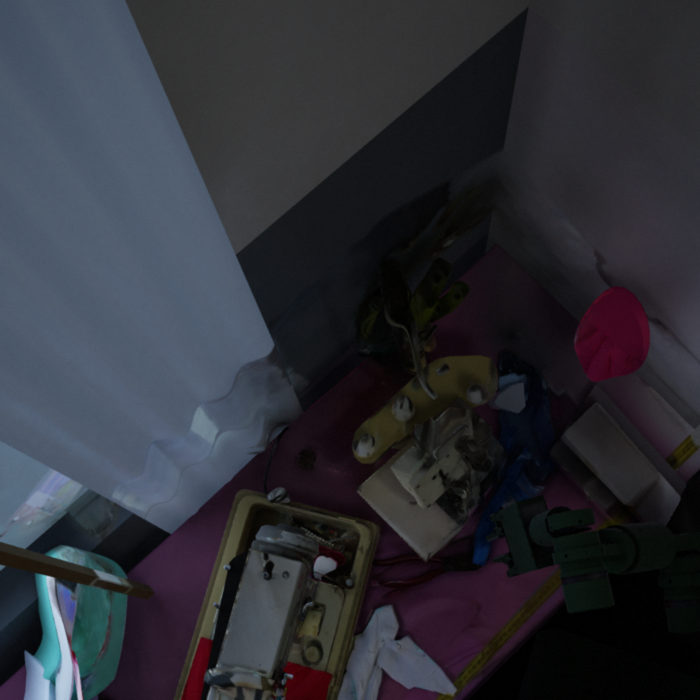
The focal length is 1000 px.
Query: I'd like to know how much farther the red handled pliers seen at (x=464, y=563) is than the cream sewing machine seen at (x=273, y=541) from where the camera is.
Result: Around 0.8 feet
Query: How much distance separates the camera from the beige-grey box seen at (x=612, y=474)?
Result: Around 5.2 feet
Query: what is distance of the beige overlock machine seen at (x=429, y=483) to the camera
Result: Around 4.8 feet
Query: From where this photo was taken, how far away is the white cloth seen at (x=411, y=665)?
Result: Around 5.1 feet
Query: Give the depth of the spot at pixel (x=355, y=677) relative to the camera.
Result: Around 5.1 feet
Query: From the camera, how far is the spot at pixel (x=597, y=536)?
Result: Around 3.9 feet
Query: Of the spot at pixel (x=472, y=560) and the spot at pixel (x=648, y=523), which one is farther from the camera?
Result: The spot at pixel (x=472, y=560)
